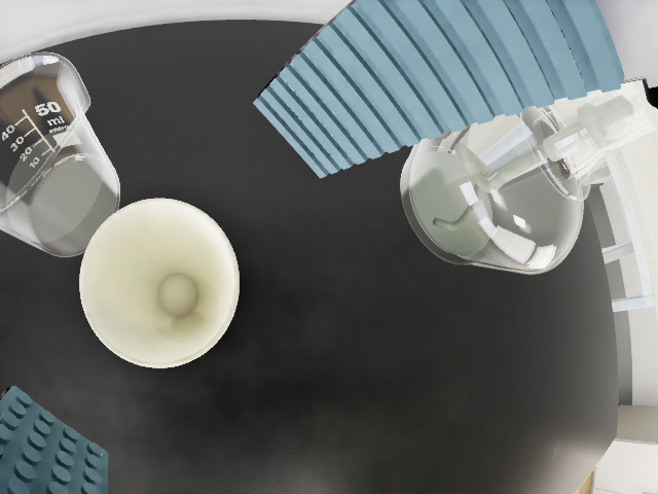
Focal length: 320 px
Distance, pixel (537, 420) to the cream ceramic crucible seen at (188, 298) (mm)? Reply in plain English.
Answer: The direct distance between pixel (537, 420) and the cream ceramic crucible seen at (188, 298) works out to 217 millimetres.
Can you tell how far the cream ceramic crucible seen at (188, 298) is from the camera (mm)? Reply in plain English.
Answer: The camera is separated from the cream ceramic crucible seen at (188, 298) by 107 millimetres.
Depth comparison between pixel (146, 347) and pixel (370, 226): which is farther? Reply in plain English.
Answer: Between pixel (146, 347) and pixel (370, 226), the greater distance from the camera belongs to pixel (370, 226).
Looking at this photo, would you say pixel (216, 363) is nearer to the camera than pixel (233, 144)? Write 1 for yes and 0 for no.
Answer: 1
Guess how far pixel (537, 420) is from the lens. Answer in mm. Reply in plain English.
Answer: The depth at pixel (537, 420) is 154 millimetres.
How far apart, point to point, are pixel (647, 237) and pixel (370, 226) (mm)? Reply in plain English.
Answer: The segment joining pixel (647, 237) and pixel (370, 226) has a length of 546 millimetres.
